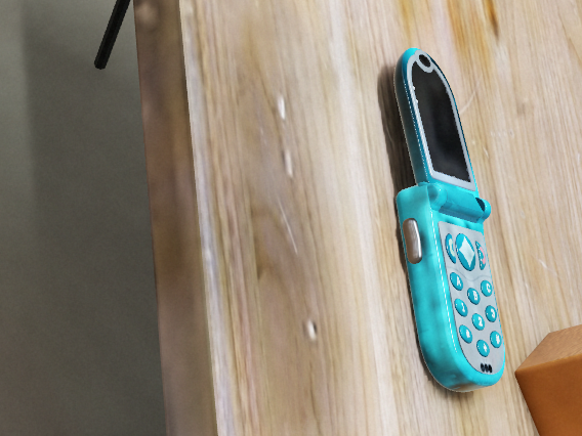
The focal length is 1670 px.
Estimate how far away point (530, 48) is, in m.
0.93
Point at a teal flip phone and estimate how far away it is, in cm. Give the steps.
Location: (437, 294)
Opposite edges: (419, 49), (472, 390)
Size in pixels = sqrt((472 - 419)^2 + (390 - 49)^2) = 345 px
True size: about 15.9 cm
Depth = focal length * true size / size in pixels = 1670 * 15.9 / 345 = 77.0 cm
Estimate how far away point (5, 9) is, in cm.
194.2
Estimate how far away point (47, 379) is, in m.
1.80
